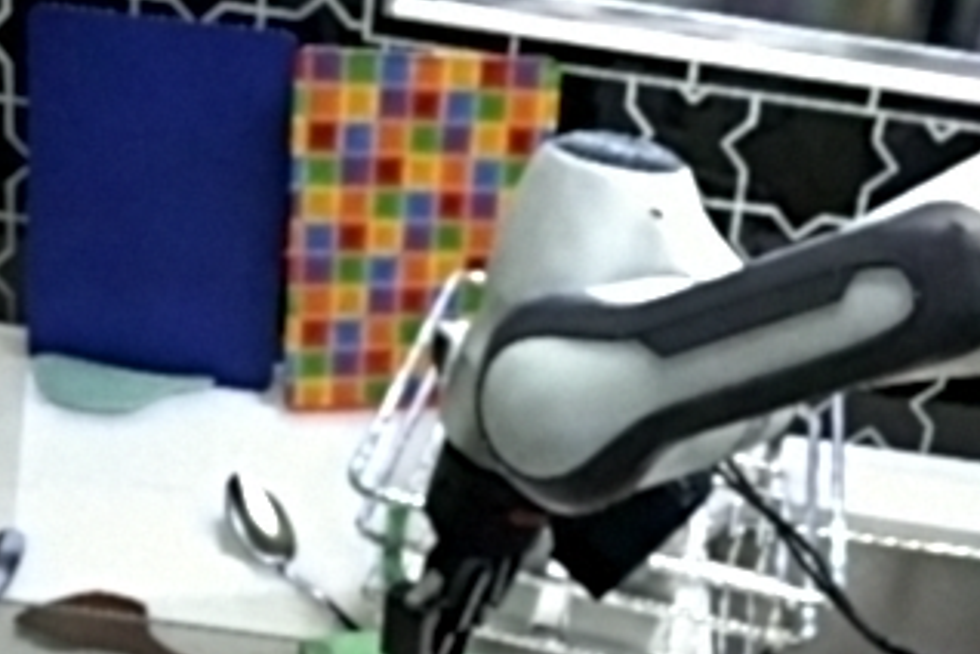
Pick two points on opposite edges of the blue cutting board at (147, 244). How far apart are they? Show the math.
True size ≈ 30.9 cm
Edges: (137, 372), (165, 18)
Size in pixels = √((165 - 137)² + (372 - 18)²) = 355 px
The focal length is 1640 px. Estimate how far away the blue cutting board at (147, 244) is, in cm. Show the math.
Depth = focal length · true size / size in pixels = 1640 · 30.9 / 355 = 142.7 cm
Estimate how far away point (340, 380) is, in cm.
144.6
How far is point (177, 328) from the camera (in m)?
1.454
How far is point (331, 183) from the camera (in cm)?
136.8
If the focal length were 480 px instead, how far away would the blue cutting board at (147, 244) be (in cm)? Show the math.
Depth = focal length · true size / size in pixels = 480 · 30.9 / 355 = 41.8 cm
